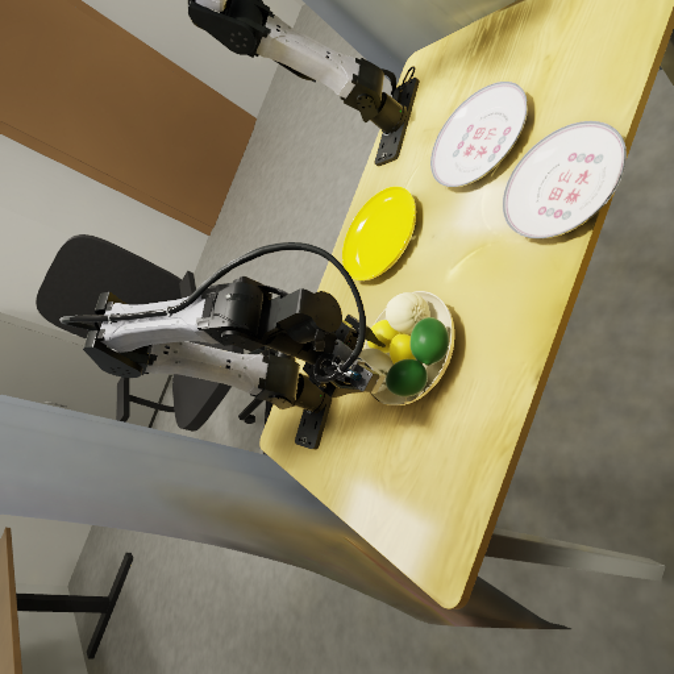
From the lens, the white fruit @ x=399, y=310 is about 813 millimetres away.
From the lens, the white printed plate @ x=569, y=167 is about 740 millimetres away.
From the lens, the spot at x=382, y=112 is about 1078 millimetres away.
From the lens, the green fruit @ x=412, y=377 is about 772 millimetres away.
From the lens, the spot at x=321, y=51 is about 986 millimetres away.
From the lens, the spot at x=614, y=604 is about 1171 millimetres away.
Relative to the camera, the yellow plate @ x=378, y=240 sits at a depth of 1041 millimetres.
